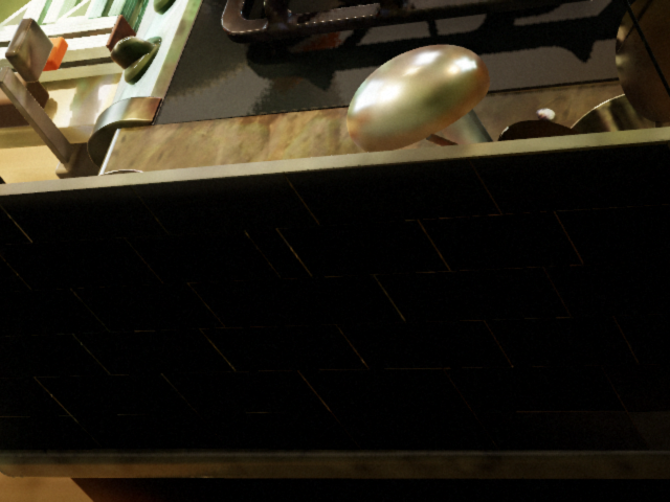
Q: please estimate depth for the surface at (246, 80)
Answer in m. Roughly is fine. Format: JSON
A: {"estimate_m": 1.7}
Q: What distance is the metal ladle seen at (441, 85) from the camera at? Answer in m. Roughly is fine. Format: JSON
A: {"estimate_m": 1.2}
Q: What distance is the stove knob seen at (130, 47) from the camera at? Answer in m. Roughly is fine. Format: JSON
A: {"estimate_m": 1.8}
